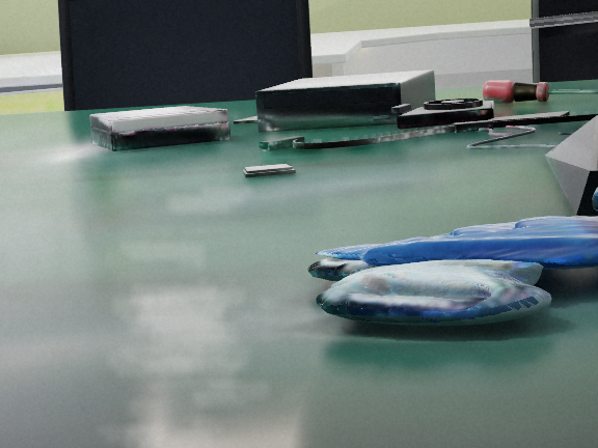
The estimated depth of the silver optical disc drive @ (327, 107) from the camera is 1.51 m.
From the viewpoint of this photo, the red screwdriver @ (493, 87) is 1.65 m away.
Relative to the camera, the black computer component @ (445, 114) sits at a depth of 1.45 m.
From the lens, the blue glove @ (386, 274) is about 0.63 m away.
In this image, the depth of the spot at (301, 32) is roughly 2.40 m.
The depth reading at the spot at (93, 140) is 1.51 m.
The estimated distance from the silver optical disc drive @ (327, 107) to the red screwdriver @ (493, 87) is 0.24 m.
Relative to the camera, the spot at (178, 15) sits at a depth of 2.44 m.
